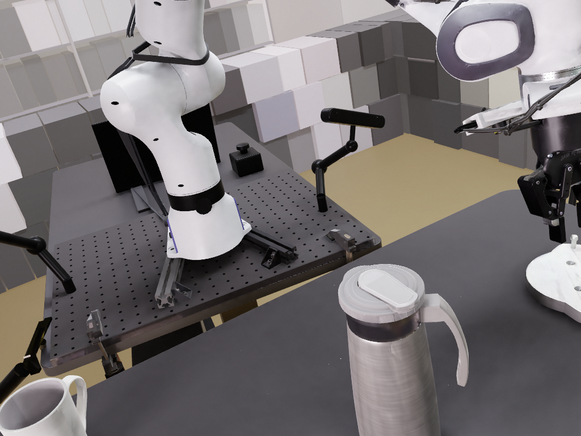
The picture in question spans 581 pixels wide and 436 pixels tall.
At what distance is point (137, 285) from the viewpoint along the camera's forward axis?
1075mm

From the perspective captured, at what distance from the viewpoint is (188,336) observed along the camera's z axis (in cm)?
149.9

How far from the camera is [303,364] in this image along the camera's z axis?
0.789 metres

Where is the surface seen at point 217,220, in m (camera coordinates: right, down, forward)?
(-0.147, 0.005, 1.050)

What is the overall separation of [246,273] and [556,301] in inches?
21.70

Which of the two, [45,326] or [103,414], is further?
[45,326]

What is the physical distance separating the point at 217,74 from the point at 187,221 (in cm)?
29.2

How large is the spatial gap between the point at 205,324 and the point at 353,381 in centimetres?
156.5

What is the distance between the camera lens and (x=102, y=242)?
4.230ft

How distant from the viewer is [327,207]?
1.238 meters

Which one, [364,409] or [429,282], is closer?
[364,409]

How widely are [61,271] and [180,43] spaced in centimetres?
53.9

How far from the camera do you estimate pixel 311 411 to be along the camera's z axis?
27.87 inches

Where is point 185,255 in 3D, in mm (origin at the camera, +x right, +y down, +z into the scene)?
(-216, 76, 1073)

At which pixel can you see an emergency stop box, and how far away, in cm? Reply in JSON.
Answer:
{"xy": [241, 167], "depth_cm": 153.8}

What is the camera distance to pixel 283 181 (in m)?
1.426

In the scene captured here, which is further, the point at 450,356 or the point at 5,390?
the point at 5,390

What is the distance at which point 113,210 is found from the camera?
150.0cm
